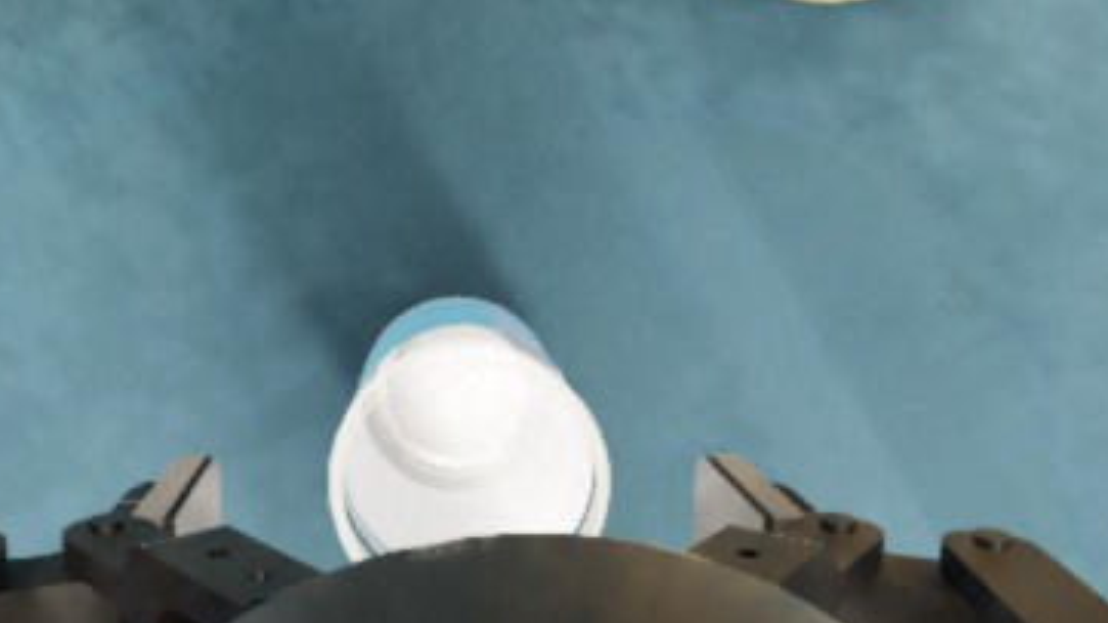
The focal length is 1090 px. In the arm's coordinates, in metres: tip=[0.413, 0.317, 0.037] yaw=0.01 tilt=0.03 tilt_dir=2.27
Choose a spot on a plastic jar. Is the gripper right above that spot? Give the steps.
Plastic jar: at (477, 446)
Where the gripper would land: (453, 461)
Gap right in the image ~ 0.004 m
Gap up in the image ~ 0.003 m
Image right, in the arm's axes = (cos(yaw), sin(yaw)) = (cos(0.01), sin(0.01)) = (1.000, 0.010)
Image up, in the arm's axes = (-sin(yaw), cos(yaw)) = (-0.010, 1.000)
Move = gap right * image right + gap up * image up = 0.004 * (1.000, 0.010) + 0.003 * (-0.010, 1.000) = (0.004, 0.003) m
New position = tip + move = (0.413, 0.317) + (0.004, 0.003) = (0.417, 0.320) m
Distance to move = sqrt(0.004**2 + 0.003**2) = 0.005 m
Lined up (within 0.02 m)? 0.005 < 0.02, so yes
